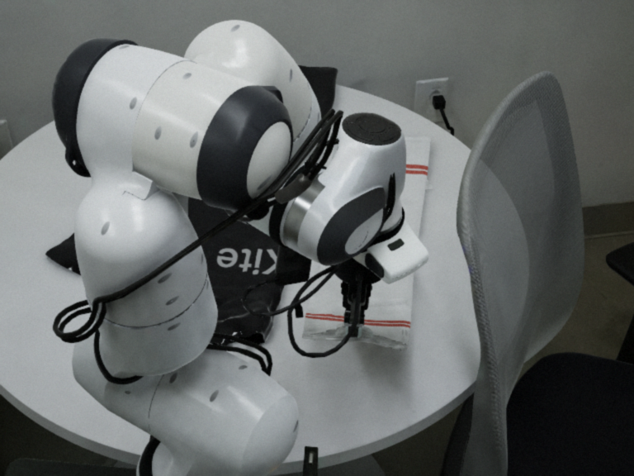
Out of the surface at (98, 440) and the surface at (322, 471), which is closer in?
surface at (98, 440)
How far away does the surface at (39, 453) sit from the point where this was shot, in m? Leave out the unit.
2.73
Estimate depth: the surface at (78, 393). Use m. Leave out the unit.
1.87
